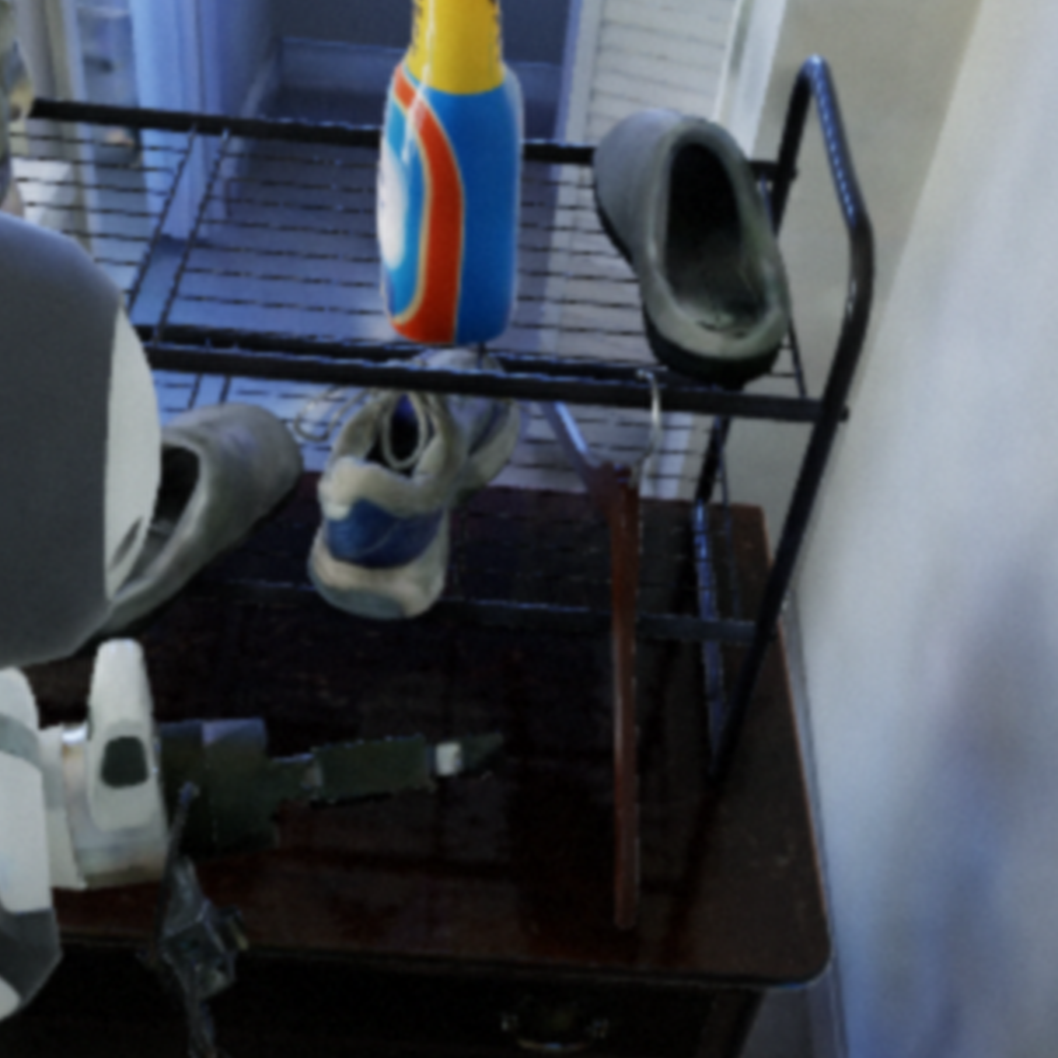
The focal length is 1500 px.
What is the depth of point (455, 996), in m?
1.016
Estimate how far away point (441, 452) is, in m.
0.943
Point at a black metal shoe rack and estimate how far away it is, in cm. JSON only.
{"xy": [759, 637], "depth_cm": 97.0}
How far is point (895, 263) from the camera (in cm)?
188.9
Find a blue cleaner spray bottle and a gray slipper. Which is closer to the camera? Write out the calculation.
Blue cleaner spray bottle: pixel (441, 235), depth ≈ 81.0 cm
Gray slipper: pixel (686, 169), depth ≈ 98.4 cm
Depths: 81.0 < 98.4
Closer to the camera: blue cleaner spray bottle
